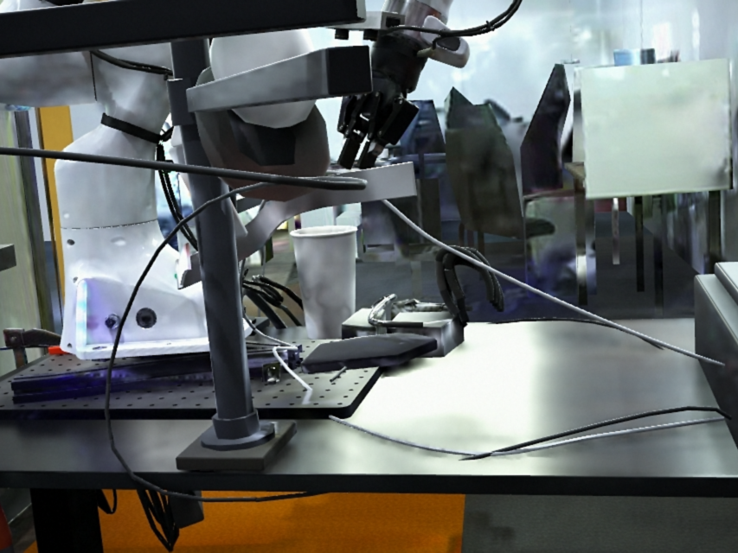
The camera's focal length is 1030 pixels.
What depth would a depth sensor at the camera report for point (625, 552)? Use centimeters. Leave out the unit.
262.1

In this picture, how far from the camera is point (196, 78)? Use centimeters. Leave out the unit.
86.8

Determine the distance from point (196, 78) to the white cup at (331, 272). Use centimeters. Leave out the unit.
52.6

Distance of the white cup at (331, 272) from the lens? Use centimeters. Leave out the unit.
135.8

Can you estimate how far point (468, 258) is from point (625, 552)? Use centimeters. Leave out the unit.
189.0

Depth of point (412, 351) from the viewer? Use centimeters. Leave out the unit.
119.9

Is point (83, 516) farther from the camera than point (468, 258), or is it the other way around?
point (83, 516)

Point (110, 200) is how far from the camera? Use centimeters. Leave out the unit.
113.8

